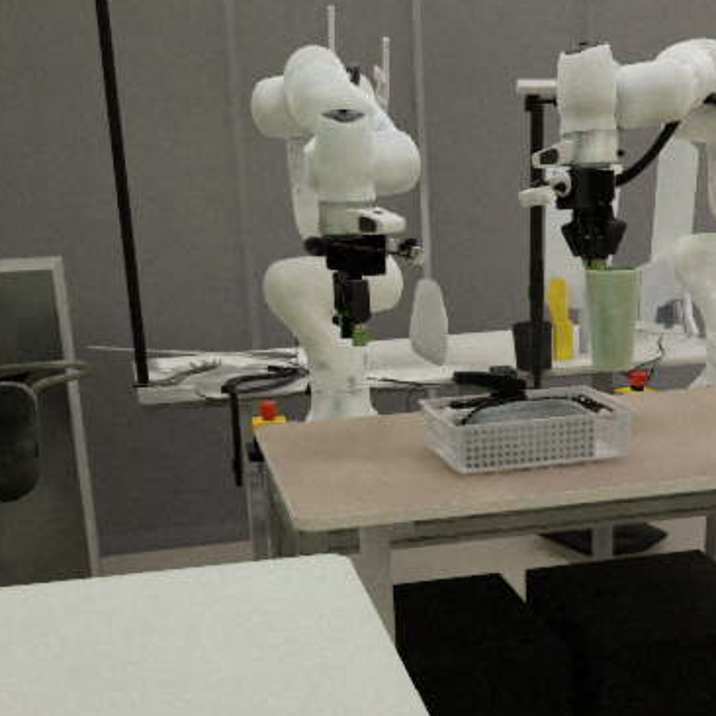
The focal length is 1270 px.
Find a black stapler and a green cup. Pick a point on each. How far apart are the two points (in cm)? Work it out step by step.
Black stapler: at (478, 384), depth ≈ 196.7 cm
Green cup: at (617, 312), depth ≈ 197.2 cm
Difference in the image plane ≈ 24.4 cm
Depth difference = 197.2 − 196.7 = 0.5 cm
Total distance = √(difference in the image plane² + depth difference²) = √(24.4² + 0.5²) = 24.4 cm
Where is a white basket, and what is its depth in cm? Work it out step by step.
Pixel: (441, 448)
Edges: (426, 438), (631, 420)
Apparent size = √((631 − 426)² + (438 − 420)²) = 206 px
True size ≈ 32.0 cm
Distance from the camera = focal length × true size ÷ apparent size = 1270 × 32.0 ÷ 206 = 197.3 cm
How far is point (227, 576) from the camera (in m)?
1.498
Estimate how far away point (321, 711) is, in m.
1.138
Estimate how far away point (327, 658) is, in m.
1.252
